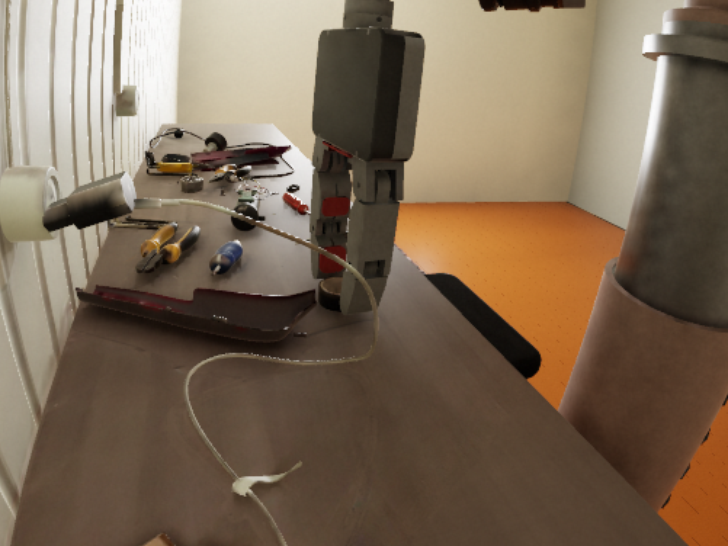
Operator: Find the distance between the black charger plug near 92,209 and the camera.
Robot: 271 millimeters.
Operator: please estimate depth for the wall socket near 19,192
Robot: 259 millimeters.
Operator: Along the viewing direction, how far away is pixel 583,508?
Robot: 283 millimeters.
